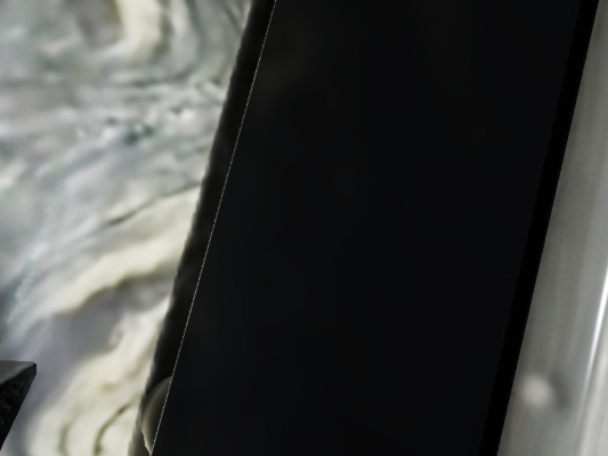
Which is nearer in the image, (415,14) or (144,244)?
(415,14)

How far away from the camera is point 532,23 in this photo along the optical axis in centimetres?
16.5

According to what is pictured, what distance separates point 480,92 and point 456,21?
0.077 ft

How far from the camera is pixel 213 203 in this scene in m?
0.27

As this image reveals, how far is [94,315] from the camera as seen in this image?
0.24 metres

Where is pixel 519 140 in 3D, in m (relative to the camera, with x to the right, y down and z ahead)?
(0.049, -0.020, 0.160)

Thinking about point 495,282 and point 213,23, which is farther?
point 213,23

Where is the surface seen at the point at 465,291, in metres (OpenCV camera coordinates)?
(0.037, 0.014, 0.160)

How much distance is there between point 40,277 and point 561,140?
0.534 ft

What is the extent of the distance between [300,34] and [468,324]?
0.11 meters

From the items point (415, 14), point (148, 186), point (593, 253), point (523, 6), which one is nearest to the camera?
point (593, 253)

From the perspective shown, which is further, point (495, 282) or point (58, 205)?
point (58, 205)

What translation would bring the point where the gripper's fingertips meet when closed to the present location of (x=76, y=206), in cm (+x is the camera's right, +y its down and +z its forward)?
(0.1, 1.3, 4.0)

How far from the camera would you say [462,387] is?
154 mm

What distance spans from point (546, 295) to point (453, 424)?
0.116 ft

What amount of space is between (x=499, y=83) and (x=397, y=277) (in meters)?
0.05

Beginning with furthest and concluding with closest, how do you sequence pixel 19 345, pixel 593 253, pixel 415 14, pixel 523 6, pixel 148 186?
1. pixel 148 186
2. pixel 19 345
3. pixel 415 14
4. pixel 523 6
5. pixel 593 253

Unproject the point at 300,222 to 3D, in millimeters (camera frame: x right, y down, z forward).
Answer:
(-1, -1, 204)

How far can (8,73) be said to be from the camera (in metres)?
0.22

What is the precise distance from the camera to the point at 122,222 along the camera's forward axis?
0.25 m

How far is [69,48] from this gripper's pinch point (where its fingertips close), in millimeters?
50

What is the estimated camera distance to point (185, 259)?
0.869 feet

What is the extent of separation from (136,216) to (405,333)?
0.12 metres

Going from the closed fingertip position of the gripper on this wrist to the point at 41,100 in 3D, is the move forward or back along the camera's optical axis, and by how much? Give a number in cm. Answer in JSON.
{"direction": "forward", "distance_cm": 2.9}

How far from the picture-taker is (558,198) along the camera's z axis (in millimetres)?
146

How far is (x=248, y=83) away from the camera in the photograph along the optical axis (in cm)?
27.6

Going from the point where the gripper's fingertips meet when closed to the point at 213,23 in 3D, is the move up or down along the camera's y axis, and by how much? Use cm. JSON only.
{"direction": "up", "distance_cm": 5.6}
